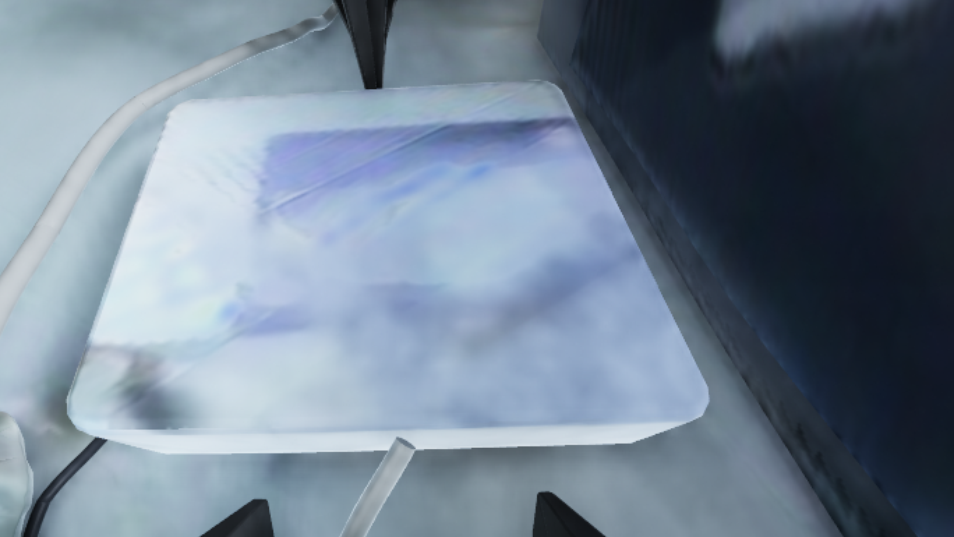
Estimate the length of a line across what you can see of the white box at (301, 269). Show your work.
Real span ~ 13.8 cm
Endpoints: (110, 275), (644, 259)
Apparent span = sqrt((644 - 110)**2 + (275 - 259)**2) = 534 px
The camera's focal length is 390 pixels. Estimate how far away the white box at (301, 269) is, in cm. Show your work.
Depth = focal length * real span / apparent span = 390 * 13.8 / 534 = 10.1 cm
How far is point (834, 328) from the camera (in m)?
0.092
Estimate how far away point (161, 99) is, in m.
0.149
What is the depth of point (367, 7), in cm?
13.6
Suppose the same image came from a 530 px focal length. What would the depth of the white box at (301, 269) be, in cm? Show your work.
Depth = focal length * real span / apparent span = 530 * 13.8 / 534 = 13.7 cm
